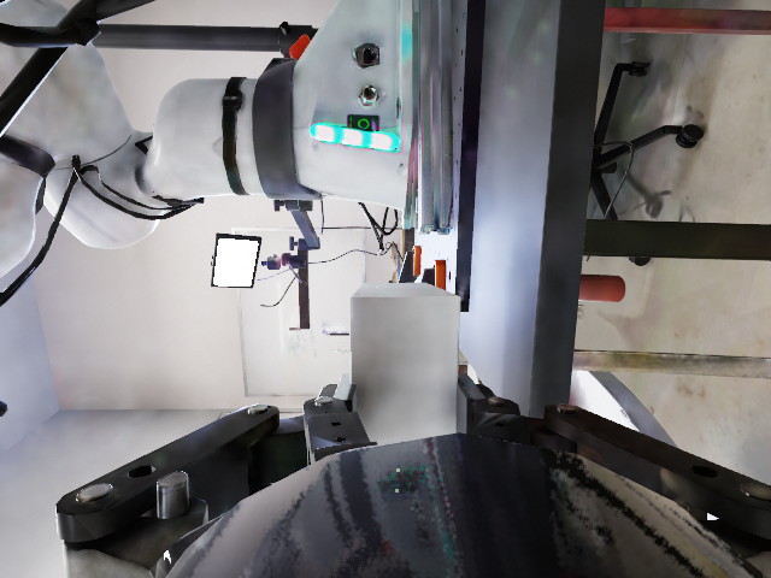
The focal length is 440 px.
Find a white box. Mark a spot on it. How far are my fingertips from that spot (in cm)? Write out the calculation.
Where the fingertips would meet: at (403, 397), depth: about 17.7 cm
White box: at (402, 310), depth: about 15.4 cm
Ahead = object depth - fingertip depth = 15.4 - 17.7 = -2.3 cm
Right of the fingertips: about -0.1 cm
Down from the fingertips: about -3.6 cm
Straight-line distance = sqrt(ahead^2 + right^2 + down^2) = sqrt((-2.3)^2 + (-0.1)^2 + (-3.6)^2) = 4.3 cm
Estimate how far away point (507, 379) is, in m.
0.239
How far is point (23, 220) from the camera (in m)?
0.359
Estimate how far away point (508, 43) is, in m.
0.249
